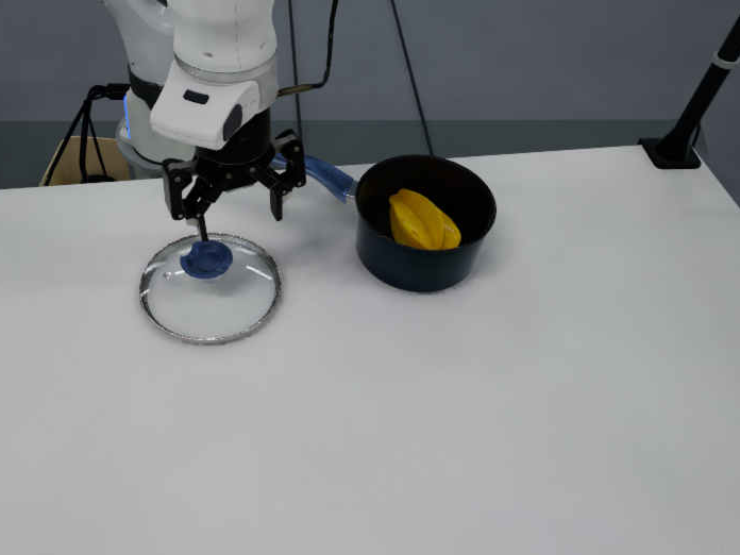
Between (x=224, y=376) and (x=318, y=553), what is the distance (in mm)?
223

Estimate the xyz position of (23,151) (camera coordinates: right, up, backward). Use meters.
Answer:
(-1.086, 0.394, -2.087)

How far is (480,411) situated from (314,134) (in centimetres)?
167.8

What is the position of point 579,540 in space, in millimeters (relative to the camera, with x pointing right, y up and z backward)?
(206, -259, -658)

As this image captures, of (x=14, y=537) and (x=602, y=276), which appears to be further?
(x=602, y=276)

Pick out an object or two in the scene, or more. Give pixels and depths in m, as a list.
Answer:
- clear glass lid (244, 285): 0.800 m
- saucepan (422, 178): 0.914 m

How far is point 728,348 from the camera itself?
33.03 inches

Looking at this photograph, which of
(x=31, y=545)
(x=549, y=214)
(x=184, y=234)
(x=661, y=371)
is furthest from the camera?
(x=549, y=214)

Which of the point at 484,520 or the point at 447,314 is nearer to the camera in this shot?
the point at 484,520

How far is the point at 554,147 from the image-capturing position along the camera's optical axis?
234.0cm

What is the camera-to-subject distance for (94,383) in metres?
0.72

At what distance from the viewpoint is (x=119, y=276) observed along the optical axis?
821mm

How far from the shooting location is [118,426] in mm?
688

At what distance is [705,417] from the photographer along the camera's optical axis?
2.523 feet

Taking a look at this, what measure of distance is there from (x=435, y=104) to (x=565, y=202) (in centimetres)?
153.8

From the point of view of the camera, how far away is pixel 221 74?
0.56m

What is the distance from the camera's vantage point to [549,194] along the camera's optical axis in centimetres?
99.8

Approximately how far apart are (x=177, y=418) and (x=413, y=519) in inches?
10.57
